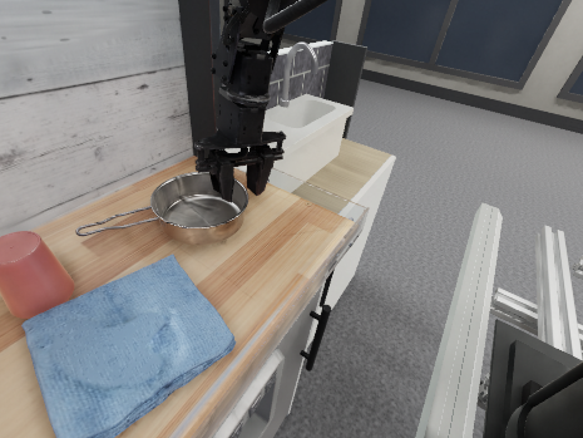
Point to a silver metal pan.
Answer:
[203, 222]

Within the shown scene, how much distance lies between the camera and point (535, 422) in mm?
164

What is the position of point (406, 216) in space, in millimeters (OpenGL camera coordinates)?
(524, 13, -1402)

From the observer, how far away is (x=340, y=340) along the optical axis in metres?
0.89

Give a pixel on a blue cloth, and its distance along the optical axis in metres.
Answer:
(126, 336), 0.208 metres

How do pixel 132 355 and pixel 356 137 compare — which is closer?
pixel 132 355

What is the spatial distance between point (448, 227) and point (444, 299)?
0.43m

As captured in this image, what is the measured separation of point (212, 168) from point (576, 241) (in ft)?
5.72

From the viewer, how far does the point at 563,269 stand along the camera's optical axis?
322 mm

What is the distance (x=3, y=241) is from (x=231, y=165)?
17.8cm

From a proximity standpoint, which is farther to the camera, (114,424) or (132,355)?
(132,355)

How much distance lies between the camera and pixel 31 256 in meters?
0.20

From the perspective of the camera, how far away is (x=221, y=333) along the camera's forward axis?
21.7 centimetres

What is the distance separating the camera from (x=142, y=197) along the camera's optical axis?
34.2 cm

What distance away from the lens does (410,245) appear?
1249 millimetres

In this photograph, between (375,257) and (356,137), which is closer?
(375,257)

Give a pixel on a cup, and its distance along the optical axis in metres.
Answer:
(28, 266), 0.199 metres

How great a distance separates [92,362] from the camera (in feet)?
0.63

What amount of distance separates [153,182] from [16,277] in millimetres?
189

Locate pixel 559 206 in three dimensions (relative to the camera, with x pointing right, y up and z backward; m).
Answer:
(1.391, 0.067, -1.617)
